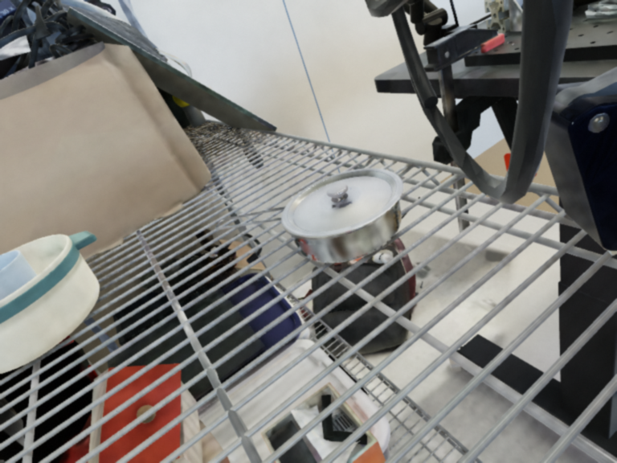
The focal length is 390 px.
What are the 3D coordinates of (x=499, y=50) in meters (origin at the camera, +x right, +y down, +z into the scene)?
(0.213, -0.202, 0.438)

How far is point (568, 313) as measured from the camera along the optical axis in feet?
1.971

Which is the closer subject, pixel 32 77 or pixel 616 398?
pixel 32 77

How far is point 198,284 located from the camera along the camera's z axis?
1.106 ft

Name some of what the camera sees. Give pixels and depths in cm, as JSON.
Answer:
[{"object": "dark grey panel", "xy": [207, 104], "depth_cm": 65.4}, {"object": "cream container", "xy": [23, 333], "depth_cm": 30.5}, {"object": "silver lid", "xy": [351, 198], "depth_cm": 29.9}, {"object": "silver pan", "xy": [338, 251], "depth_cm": 28.2}]

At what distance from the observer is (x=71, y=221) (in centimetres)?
46.5

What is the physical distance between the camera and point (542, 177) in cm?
153.1

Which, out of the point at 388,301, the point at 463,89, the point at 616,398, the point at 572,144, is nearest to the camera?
the point at 572,144

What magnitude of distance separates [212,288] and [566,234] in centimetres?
47.9

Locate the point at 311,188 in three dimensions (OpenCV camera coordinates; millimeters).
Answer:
(2, -38, 343)

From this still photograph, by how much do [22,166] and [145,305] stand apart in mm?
262

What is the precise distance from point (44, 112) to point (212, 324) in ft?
1.208

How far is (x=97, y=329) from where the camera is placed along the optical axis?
1096 millimetres

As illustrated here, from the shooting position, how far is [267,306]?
282 mm

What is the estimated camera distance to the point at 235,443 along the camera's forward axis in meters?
0.199

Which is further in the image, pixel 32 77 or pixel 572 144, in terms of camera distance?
pixel 32 77

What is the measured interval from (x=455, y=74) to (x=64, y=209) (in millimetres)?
487

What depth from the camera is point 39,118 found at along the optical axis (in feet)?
1.522
